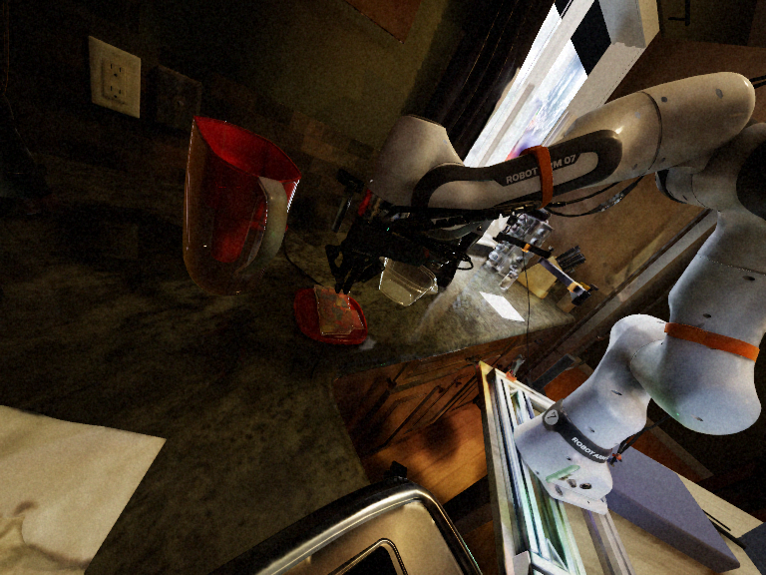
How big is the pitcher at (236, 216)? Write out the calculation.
Real span ≈ 30.2 cm
Edge pixels: (226, 295), (249, 130)
Span in the image = sqrt((249 - 226)^2 + (295 - 130)^2) = 167 px
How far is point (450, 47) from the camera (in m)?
0.858
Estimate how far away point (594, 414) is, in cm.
52.9
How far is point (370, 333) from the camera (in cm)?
60.1
